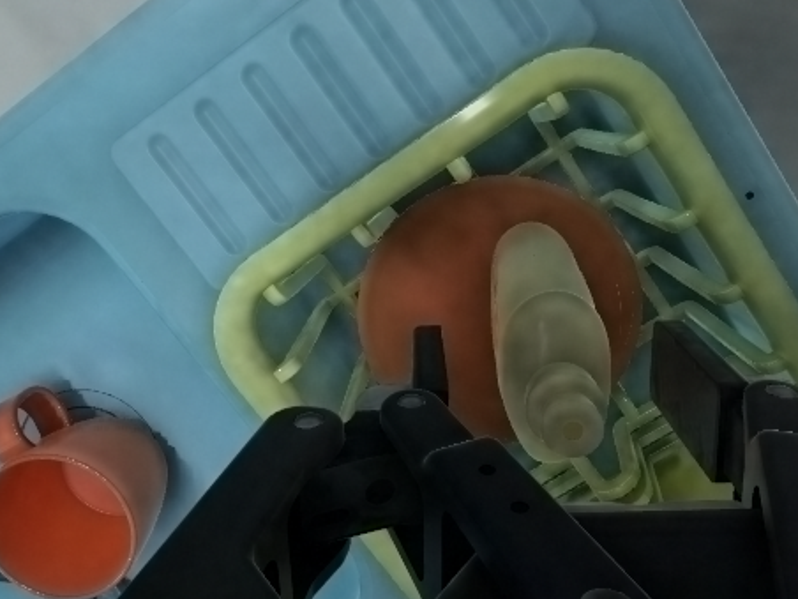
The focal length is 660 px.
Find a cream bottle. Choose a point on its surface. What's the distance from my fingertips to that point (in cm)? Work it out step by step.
Where the fingertips would meet: pixel (545, 351), depth ≈ 17.0 cm
Cream bottle: pixel (525, 329), depth ≈ 16.2 cm
Ahead = object depth - fingertip depth = 16.2 - 17.0 = -0.8 cm
Right of the fingertips ≈ -0.7 cm
Down from the fingertips ≈ -0.7 cm
Distance = √(ahead² + right² + down²) = √((-0.8)² + (-0.7)² + (-0.7)²) = 1.3 cm
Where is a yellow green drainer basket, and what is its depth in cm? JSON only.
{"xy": [569, 66], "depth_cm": 16.4}
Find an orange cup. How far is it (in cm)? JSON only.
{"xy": [36, 527], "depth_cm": 25.4}
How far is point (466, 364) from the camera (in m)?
0.24
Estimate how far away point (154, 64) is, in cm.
17.5
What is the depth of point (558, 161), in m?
0.23
